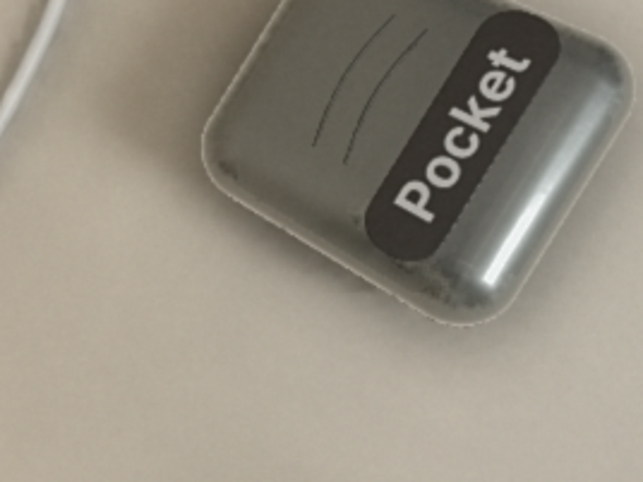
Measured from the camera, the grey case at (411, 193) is 0.077 m away.
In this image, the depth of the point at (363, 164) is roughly 0.079 m.
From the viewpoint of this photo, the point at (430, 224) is 0.076 m away.
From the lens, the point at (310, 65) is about 0.082 m away.
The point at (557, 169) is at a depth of 0.076 m.
